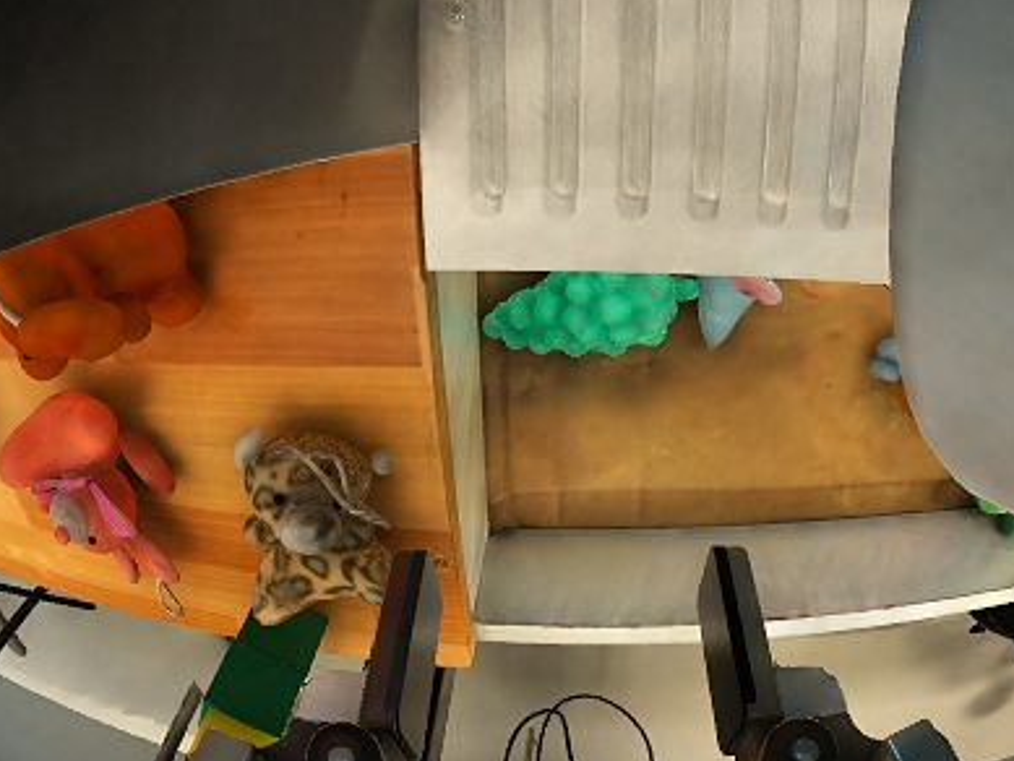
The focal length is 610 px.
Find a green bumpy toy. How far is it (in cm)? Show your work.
Pixel: (590, 319)
Edge pixels: (488, 314), (675, 314)
Apparent size = 675 - 488 = 187 px
Actual size ≈ 7.3 cm
Distance from the camera = focal length · actual size / apparent size = 610 · 7.3 / 187 = 23.8 cm
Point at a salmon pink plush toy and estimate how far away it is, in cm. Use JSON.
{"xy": [100, 517], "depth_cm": 16.1}
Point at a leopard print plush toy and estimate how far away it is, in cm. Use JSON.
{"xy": [321, 522], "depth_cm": 15.3}
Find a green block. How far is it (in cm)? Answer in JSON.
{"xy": [235, 681], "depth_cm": 16.7}
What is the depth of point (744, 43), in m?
0.13
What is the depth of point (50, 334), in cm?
9.3
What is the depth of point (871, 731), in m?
1.20
